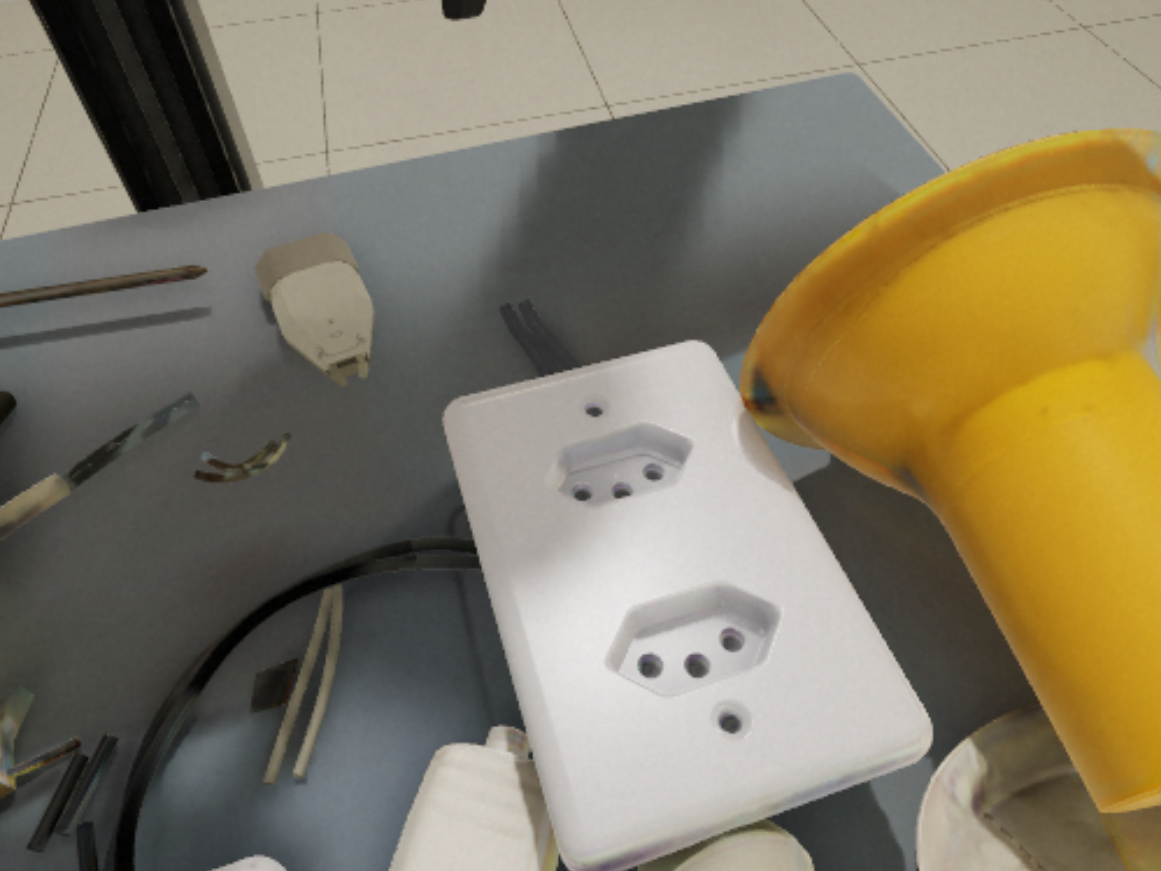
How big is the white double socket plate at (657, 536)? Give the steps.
True span ≈ 11.4 cm
Edge pixels: (627, 356), (754, 821)
Span in the image = √((754 - 627)² + (821 - 356)²) = 482 px
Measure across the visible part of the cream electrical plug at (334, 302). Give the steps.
True span ≈ 3.0 cm
Edge pixels: (279, 324), (365, 290)
Span in the image = √((365 - 279)² + (324 - 290)²) = 92 px
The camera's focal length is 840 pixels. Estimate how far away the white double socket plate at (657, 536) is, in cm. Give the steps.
Distance from the camera = focal length · true span / span in the image = 840 · 11.4 / 482 = 19.9 cm
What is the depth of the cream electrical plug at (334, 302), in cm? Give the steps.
Distance from the camera = focal length · true span / span in the image = 840 · 3.0 / 92 = 27.4 cm
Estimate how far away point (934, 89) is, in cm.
169.3
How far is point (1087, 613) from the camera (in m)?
0.15
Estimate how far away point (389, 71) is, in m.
1.76
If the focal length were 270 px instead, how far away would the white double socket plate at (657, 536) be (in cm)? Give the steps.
Distance from the camera = focal length · true span / span in the image = 270 · 11.4 / 482 = 6.4 cm
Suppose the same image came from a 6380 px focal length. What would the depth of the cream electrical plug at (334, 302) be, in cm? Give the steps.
Distance from the camera = focal length · true span / span in the image = 6380 · 3.0 / 92 = 208.0 cm
